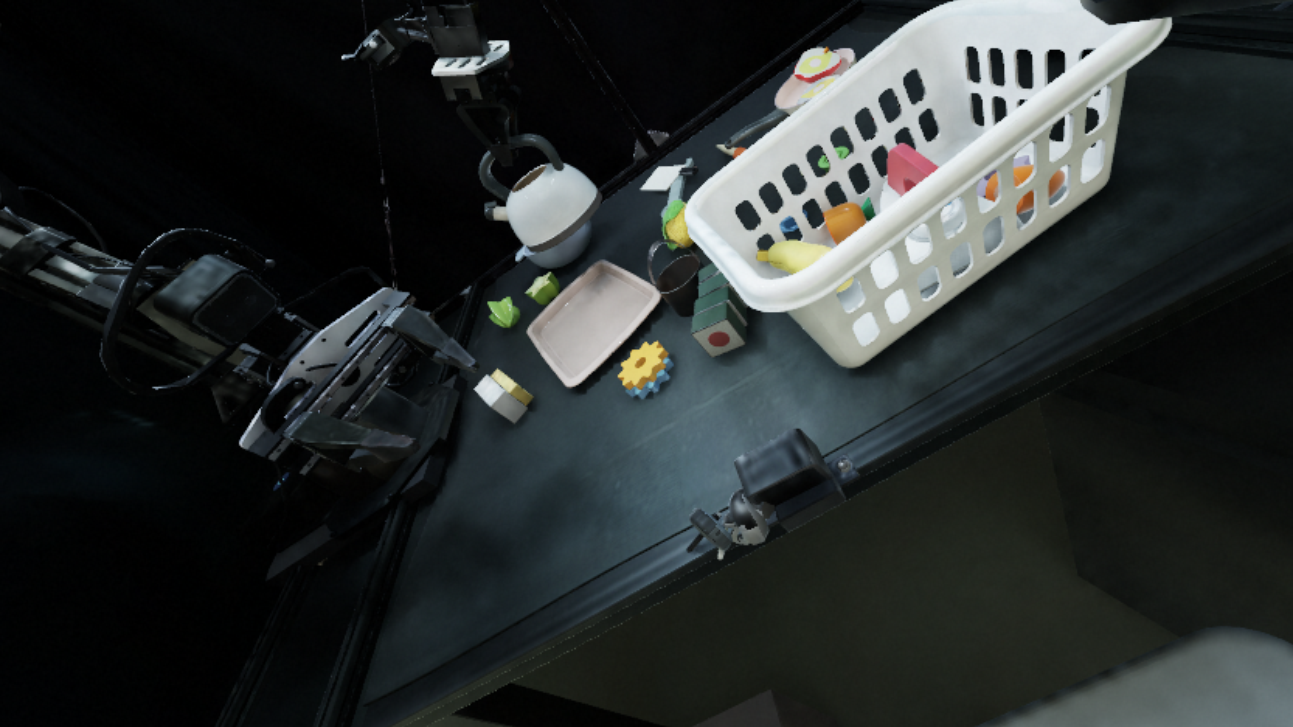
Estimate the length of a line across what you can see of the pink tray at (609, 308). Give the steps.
Real size ≈ 15.2 cm
Edges: (546, 363), (634, 275)
Size in pixels = √((634 - 546)² + (363 - 275)²) = 124 px
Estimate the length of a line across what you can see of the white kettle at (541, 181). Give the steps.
Real size ≈ 10.5 cm
Edges: (506, 220), (561, 160)
Size in pixels = √((561 - 506)² + (220 - 160)²) = 81 px
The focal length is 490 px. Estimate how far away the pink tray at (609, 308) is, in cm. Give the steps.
Distance from the camera = focal length × real size / size in pixels = 490 × 15.2 / 124 = 60.1 cm
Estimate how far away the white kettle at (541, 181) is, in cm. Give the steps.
Distance from the camera = focal length × real size / size in pixels = 490 × 10.5 / 81 = 63.5 cm
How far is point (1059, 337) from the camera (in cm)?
29.0
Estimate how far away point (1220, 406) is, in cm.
35.9
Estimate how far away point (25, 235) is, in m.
0.411
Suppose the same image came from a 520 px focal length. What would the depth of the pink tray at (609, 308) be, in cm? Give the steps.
Distance from the camera = focal length × real size / size in pixels = 520 × 15.2 / 124 = 63.7 cm
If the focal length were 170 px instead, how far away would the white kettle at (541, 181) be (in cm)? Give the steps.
Distance from the camera = focal length × real size / size in pixels = 170 × 10.5 / 81 = 22.0 cm
